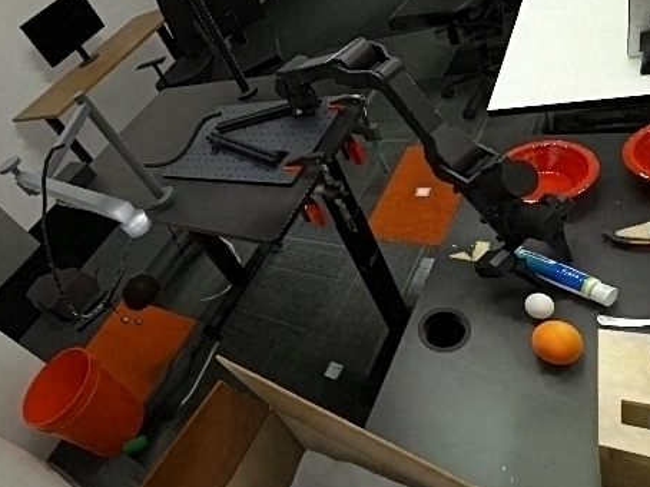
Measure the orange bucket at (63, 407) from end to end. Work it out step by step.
Actual size: about 46.6 cm
Opposite edges: (35, 376), (140, 428)
Apparent size = sqrt((140 - 35)^2 + (428 - 376)^2) = 117 px
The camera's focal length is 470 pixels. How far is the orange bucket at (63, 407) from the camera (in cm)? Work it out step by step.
Depth = focal length * actual size / apparent size = 470 * 46.6 / 117 = 187.2 cm
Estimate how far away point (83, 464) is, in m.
1.916
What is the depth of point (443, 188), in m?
2.069
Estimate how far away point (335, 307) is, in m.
1.883
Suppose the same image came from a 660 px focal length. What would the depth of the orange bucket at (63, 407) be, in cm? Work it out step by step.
Depth = focal length * actual size / apparent size = 660 * 46.6 / 117 = 262.9 cm
